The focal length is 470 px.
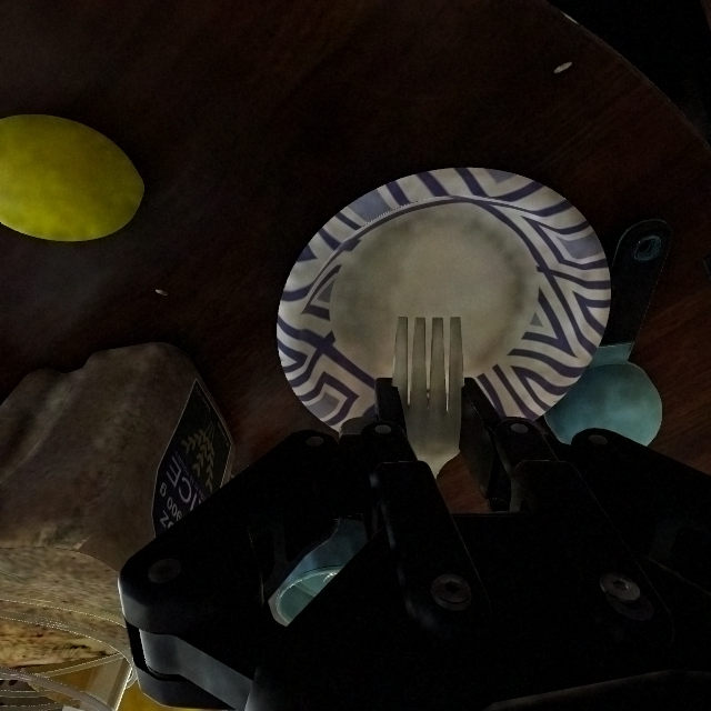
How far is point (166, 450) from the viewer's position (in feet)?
0.700

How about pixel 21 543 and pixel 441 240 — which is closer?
pixel 21 543

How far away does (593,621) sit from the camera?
0.067 meters

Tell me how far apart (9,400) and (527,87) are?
0.282m

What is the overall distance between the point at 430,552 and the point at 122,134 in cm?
20.0

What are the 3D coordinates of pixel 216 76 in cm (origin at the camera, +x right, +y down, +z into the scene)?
(-5.4, -10.8, 18.1)

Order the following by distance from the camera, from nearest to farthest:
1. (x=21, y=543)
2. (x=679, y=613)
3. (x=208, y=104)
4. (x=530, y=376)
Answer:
1. (x=679, y=613)
2. (x=21, y=543)
3. (x=208, y=104)
4. (x=530, y=376)

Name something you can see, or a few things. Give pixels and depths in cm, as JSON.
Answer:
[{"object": "yellow toy lemon", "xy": [62, 191], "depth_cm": 16.4}, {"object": "beige fork", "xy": [433, 424], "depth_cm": 15.9}]

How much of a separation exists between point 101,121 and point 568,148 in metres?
0.193

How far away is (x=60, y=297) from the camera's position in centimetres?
23.8

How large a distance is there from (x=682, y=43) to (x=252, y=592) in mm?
1485

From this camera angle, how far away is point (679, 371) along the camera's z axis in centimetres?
27.5

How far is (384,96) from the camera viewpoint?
0.610 feet

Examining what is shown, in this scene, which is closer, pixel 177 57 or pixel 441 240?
pixel 177 57

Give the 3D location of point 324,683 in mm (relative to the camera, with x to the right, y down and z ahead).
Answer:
(-4, 44, 62)

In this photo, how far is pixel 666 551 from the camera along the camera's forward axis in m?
0.106

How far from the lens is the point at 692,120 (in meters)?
1.186

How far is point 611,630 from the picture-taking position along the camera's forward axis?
65 mm
